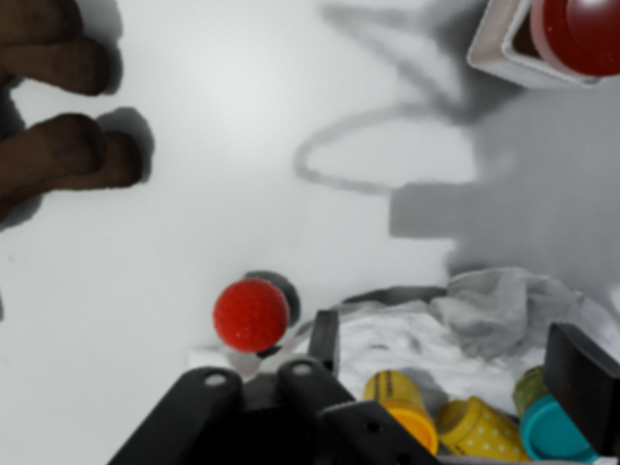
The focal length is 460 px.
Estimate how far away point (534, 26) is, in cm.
16.0
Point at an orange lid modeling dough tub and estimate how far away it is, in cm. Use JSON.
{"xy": [395, 380], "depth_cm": 29.4}
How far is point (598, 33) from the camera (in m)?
0.151
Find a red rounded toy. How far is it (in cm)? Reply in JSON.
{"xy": [257, 328], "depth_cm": 26.5}
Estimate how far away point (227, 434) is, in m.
0.098
